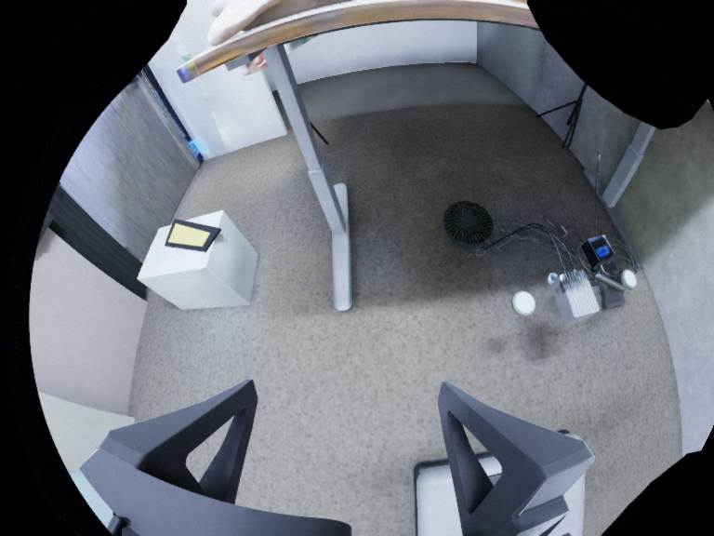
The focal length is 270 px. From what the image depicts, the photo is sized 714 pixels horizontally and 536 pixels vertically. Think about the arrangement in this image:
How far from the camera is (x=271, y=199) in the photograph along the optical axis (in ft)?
4.512

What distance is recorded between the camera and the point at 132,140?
3.643 ft

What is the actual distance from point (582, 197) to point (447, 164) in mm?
771

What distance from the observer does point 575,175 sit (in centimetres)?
110.8

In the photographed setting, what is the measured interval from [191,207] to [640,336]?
2.540 m

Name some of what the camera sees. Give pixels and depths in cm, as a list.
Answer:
- white box (196, 259): 82.1 cm
- floor fan (472, 228): 97.2 cm

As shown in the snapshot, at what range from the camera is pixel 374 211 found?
3.906 ft

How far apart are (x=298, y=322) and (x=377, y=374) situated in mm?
353

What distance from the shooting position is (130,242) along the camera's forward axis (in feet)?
3.793

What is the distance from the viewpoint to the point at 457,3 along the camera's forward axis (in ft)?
0.578

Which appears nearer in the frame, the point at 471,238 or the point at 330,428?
the point at 330,428

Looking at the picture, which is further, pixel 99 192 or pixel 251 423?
pixel 99 192

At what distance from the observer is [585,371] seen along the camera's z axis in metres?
0.660

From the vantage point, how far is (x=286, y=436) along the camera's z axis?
762 mm

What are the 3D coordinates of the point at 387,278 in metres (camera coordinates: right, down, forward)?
(0.114, 0.040, 1.006)

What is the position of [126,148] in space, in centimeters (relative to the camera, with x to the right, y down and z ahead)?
(-137.7, -71.5, 107.6)

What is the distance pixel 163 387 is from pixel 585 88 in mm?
2634

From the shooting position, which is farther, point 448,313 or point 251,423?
point 448,313
